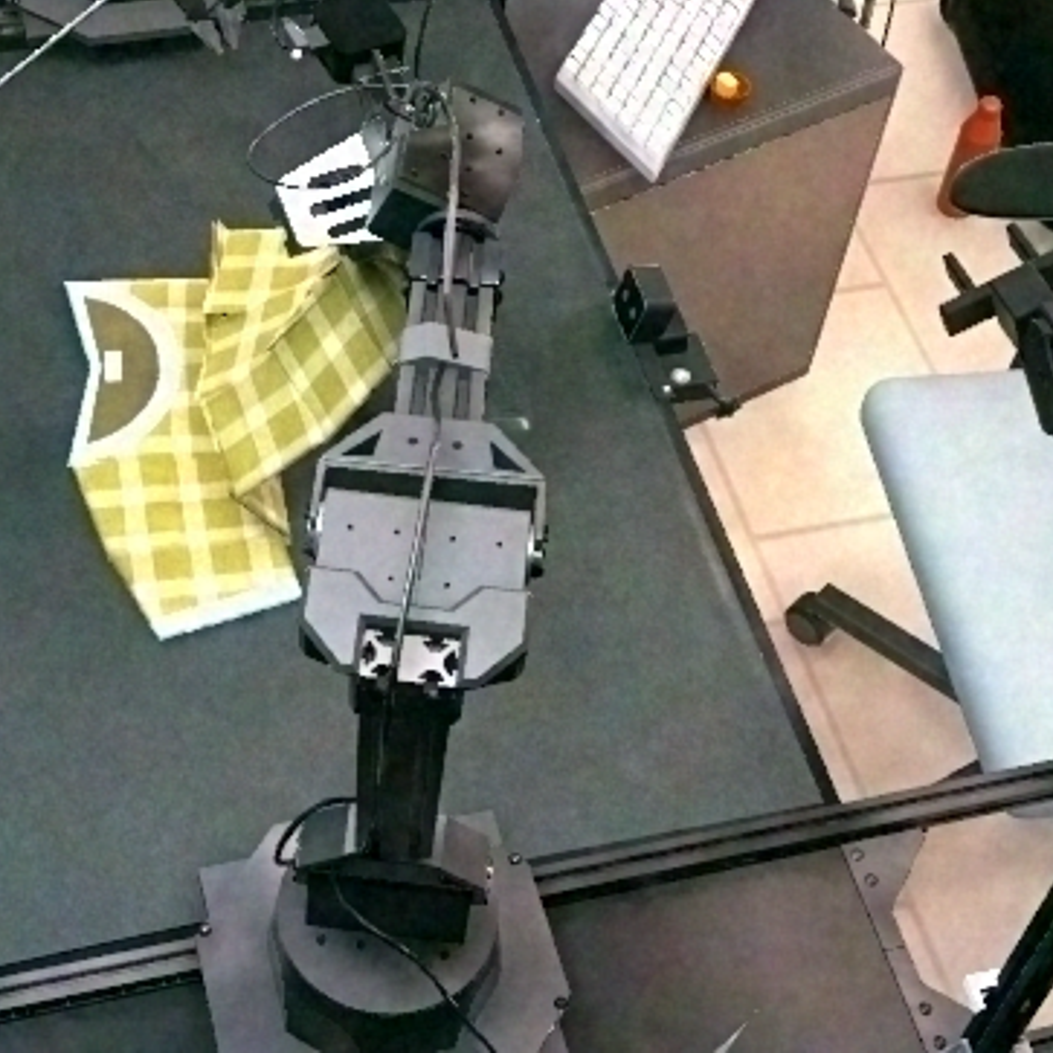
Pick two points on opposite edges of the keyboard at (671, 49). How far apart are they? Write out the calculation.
True size ≈ 14.0 cm
Endpoints: (597, 9), (713, 73)
Size in pixels = √((713 − 597)² + (73 − 9)²) = 132 px
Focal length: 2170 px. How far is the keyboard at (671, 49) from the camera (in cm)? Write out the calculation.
Distance from the camera = focal length × true size ÷ size in pixels = 2170 × 14.0 ÷ 132 = 230.2 cm
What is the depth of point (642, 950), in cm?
131.3
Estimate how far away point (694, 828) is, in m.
1.370
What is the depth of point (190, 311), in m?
1.619
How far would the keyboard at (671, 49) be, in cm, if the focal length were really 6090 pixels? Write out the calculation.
Distance from the camera = focal length × true size ÷ size in pixels = 6090 × 14.0 ÷ 132 = 645.9 cm
